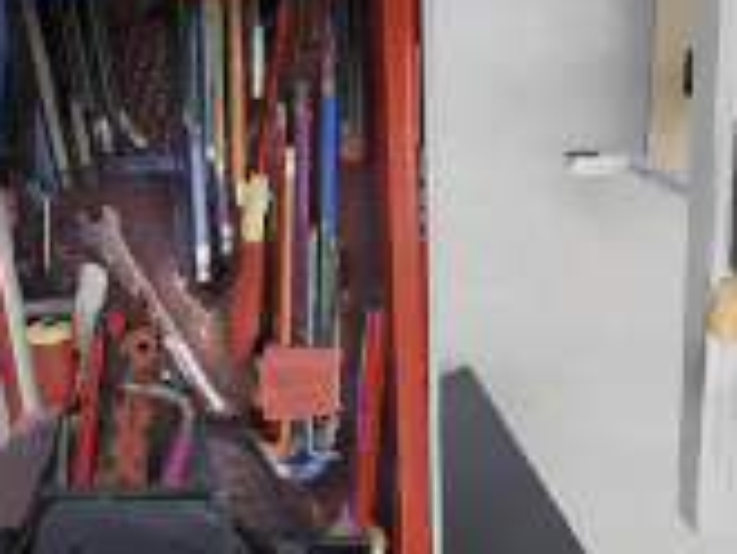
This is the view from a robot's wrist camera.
From this vantage point, how far off is the mesh mat located at [158, 203], in inches? Leave out the unit.
Answer: 15.2
In terms of depth, which comes first from the camera: point [524, 484] or point [113, 399]?
Answer: point [113, 399]
Q: distance between point [113, 399] and the mesh mat located at [158, 203], in inches? Leave out the unit.
Answer: 4.6
Tell me how far it is between point [82, 516] and point [426, 167]. I need it in inches. Leave out the unit.
Answer: 11.0
